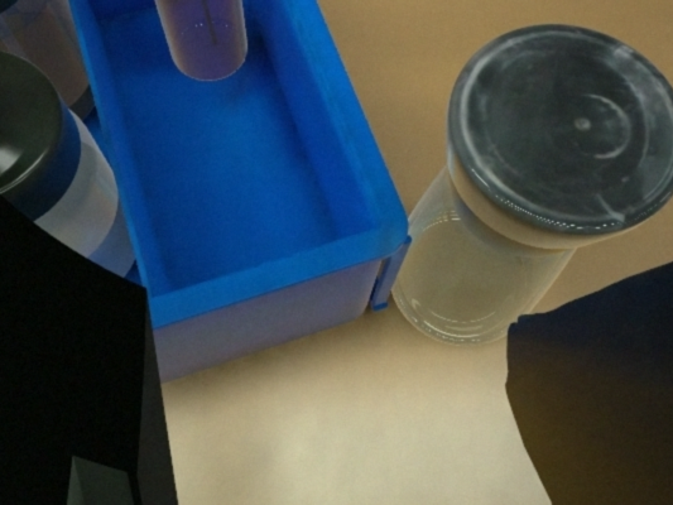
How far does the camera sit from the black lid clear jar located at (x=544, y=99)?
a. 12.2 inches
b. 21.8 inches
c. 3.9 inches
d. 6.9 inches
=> d
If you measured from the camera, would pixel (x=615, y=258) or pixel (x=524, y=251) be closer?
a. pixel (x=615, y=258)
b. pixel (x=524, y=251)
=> b
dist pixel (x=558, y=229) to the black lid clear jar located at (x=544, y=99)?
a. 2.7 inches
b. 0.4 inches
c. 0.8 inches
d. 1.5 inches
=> d
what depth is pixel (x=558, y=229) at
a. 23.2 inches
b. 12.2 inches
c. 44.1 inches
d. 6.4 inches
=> d
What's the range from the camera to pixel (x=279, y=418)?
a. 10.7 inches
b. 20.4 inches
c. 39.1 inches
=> a
